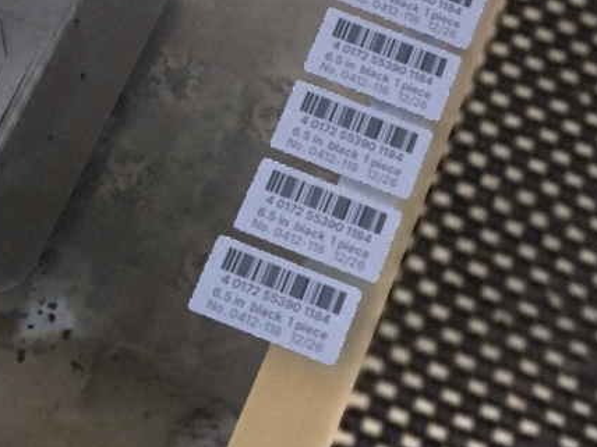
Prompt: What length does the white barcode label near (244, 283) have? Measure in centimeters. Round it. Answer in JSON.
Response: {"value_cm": 3}

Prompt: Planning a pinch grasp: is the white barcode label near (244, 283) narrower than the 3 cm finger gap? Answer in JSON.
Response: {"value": true}

